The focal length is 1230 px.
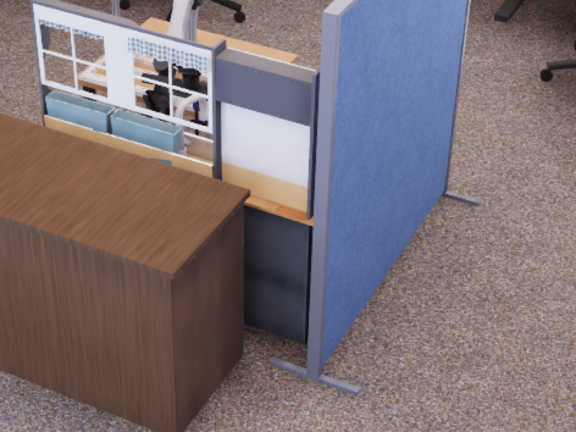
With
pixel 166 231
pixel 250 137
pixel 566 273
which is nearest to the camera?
pixel 166 231

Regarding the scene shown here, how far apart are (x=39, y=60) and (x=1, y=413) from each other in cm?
114.7

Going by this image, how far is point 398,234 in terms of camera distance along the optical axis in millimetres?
4474

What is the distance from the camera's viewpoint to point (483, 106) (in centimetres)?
551.5

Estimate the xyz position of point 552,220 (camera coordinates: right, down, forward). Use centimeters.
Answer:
(103.5, 1.7, 483.1)

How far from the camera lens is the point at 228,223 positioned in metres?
3.73

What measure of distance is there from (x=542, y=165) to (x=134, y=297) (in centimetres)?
221.9

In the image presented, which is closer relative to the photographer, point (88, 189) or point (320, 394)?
point (88, 189)

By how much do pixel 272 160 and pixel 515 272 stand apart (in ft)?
3.88

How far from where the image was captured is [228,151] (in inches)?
155.36

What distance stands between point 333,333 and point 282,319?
20.3cm

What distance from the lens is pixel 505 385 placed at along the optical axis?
4.08 meters

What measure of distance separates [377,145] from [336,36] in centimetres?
69.8

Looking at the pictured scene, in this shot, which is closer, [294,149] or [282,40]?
[294,149]

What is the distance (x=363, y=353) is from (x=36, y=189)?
4.055 ft

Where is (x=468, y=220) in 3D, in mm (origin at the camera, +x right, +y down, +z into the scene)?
(703, 17, 4817)

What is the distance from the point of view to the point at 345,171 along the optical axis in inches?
146.57

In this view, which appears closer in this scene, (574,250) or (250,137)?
(250,137)

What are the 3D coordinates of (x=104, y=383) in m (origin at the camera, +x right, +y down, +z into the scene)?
(-0.573, 0.523, 3.860)

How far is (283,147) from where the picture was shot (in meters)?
3.83

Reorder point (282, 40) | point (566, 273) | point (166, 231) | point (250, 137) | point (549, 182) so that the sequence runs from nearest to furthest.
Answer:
point (166, 231) → point (250, 137) → point (566, 273) → point (549, 182) → point (282, 40)

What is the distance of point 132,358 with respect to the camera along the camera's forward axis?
146.83 inches

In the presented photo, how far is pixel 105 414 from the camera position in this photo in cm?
392.8
